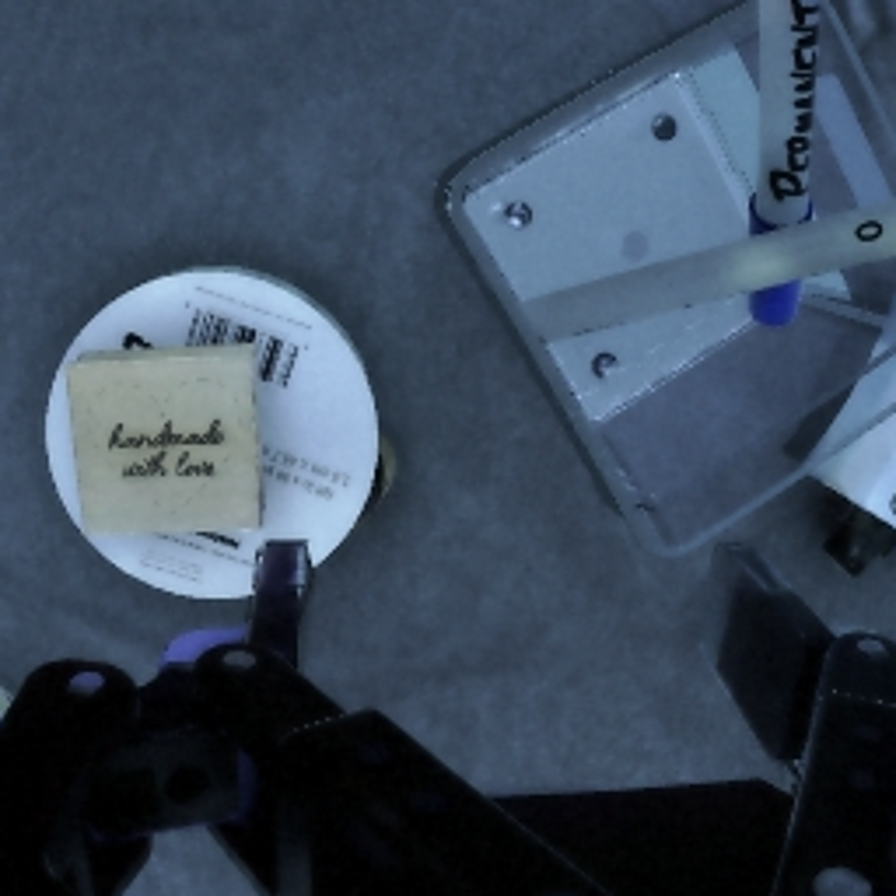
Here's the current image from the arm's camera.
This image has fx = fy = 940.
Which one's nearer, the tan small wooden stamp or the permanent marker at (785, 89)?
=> the permanent marker
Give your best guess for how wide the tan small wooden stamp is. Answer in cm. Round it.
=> about 5 cm
